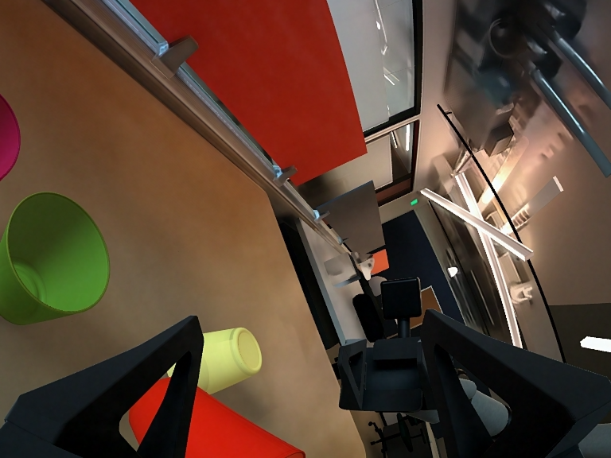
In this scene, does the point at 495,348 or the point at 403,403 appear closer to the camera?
the point at 495,348

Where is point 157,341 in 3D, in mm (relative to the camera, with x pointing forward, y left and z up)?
(80, 45, -34)

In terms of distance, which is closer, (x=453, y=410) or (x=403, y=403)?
(x=453, y=410)

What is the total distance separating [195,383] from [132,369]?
4.3 cm

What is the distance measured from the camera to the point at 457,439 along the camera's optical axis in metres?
0.074

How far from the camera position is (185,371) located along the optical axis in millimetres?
95

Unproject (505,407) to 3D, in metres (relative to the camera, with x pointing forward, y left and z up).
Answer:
(0.353, -0.323, -0.288)

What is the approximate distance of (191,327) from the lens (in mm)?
102

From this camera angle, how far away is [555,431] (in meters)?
0.036

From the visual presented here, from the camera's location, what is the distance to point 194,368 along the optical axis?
0.327 feet

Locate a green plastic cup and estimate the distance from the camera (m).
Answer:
(64, 254), 0.174 m

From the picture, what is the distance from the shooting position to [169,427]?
0.261ft

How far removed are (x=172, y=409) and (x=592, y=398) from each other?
0.389 ft

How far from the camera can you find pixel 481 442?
0.235 ft

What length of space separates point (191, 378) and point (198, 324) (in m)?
0.022

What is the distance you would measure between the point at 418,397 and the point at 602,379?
210 millimetres

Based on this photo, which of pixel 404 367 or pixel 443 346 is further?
pixel 404 367

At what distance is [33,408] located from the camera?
0.118 feet
